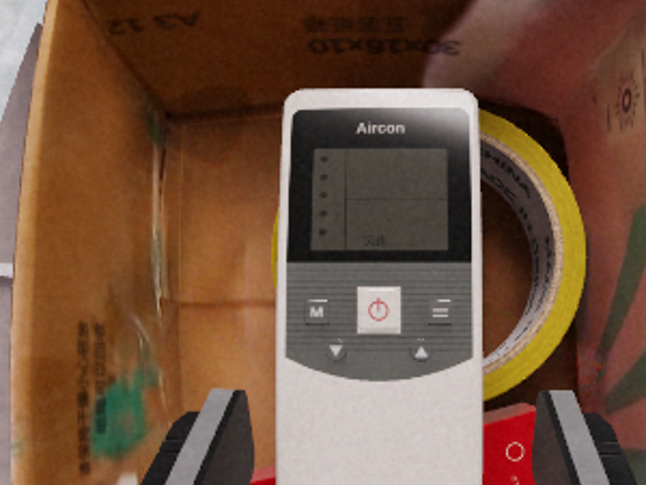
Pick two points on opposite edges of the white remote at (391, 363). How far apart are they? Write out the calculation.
Real size ~ 5.4 cm
Edges: (275, 363), (481, 363)
Apparent size = 481 - 275 = 206 px
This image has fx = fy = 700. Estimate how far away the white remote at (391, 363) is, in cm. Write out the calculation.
Distance from the camera = focal length * real size / apparent size = 700 * 5.4 / 206 = 18.3 cm
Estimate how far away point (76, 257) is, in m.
0.169
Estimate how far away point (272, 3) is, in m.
0.179
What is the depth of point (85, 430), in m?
0.168
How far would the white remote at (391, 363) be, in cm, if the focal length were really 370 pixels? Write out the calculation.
Distance from the camera = focal length * real size / apparent size = 370 * 5.4 / 206 = 9.7 cm
